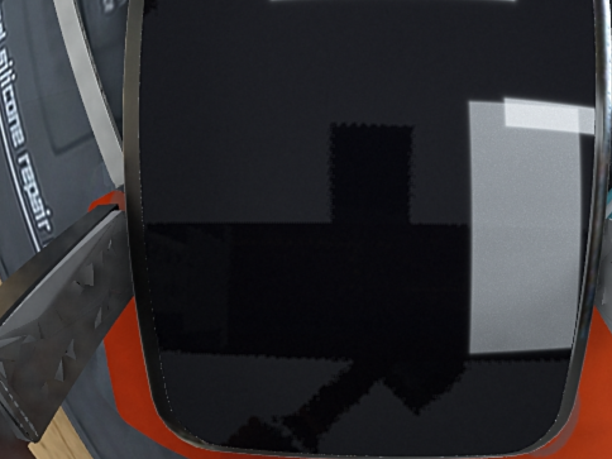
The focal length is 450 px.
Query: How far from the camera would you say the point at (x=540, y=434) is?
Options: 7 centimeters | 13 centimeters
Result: 7 centimeters
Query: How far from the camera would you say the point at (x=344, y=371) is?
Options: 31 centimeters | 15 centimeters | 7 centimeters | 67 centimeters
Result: 7 centimeters
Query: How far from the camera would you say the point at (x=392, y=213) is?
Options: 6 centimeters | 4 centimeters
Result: 6 centimeters
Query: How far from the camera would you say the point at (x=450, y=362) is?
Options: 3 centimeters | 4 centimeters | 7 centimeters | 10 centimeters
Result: 7 centimeters
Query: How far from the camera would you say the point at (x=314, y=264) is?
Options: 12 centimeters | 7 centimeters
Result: 7 centimeters
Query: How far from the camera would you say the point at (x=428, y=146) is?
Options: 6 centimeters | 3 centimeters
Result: 6 centimeters
